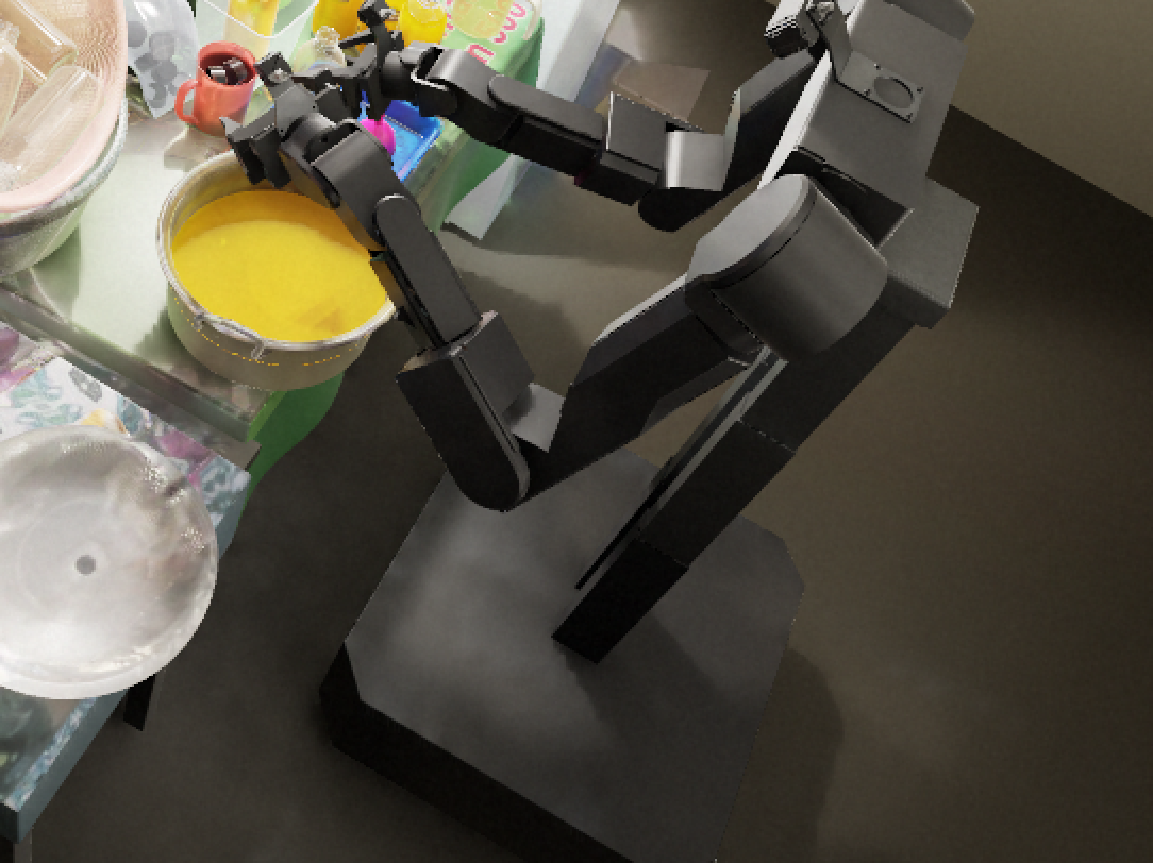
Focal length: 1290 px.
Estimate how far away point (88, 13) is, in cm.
143.4
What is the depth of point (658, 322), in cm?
111.7
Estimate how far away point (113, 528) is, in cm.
127.0
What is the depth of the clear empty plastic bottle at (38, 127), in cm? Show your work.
Physical span ≈ 6.2 cm
Edges: (19, 109), (65, 152)
Span in pixels = sqrt((65 - 19)^2 + (152 - 109)^2) = 63 px
Distance = focal length * physical span / span in pixels = 1290 * 6.2 / 63 = 127.0 cm
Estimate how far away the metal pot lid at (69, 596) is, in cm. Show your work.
Physical span ≈ 26.4 cm
Edges: (69, 425), (69, 698)
Span in pixels = 698 - 425 = 273 px
Distance = focal length * physical span / span in pixels = 1290 * 26.4 / 273 = 124.7 cm
